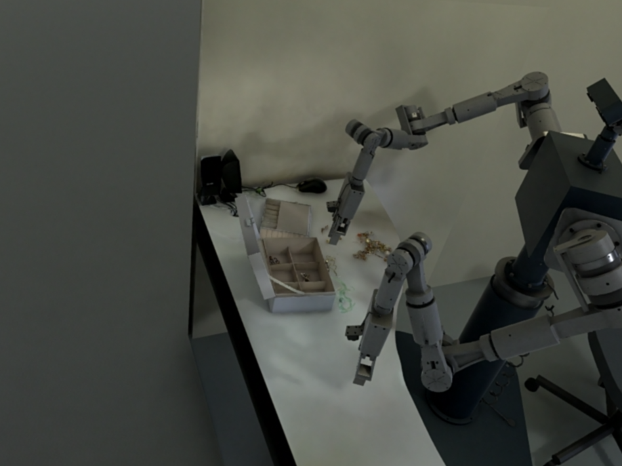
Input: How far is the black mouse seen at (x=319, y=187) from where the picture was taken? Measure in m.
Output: I'd estimate 1.82 m.
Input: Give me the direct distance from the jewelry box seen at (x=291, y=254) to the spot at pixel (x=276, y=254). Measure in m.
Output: Estimated: 0.05 m.
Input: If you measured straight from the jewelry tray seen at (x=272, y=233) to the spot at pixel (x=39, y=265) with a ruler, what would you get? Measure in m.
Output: I get 1.34 m.
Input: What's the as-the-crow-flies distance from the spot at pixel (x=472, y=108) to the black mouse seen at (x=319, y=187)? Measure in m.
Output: Straight line: 0.57 m.
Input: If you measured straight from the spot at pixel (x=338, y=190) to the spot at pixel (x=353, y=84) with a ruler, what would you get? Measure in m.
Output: Straight line: 0.38 m.
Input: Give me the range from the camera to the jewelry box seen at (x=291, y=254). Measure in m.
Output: Close to 1.55 m.
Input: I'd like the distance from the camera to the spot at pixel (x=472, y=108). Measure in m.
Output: Close to 1.52 m.
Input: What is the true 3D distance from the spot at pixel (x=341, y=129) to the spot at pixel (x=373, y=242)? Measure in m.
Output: Close to 0.41 m.
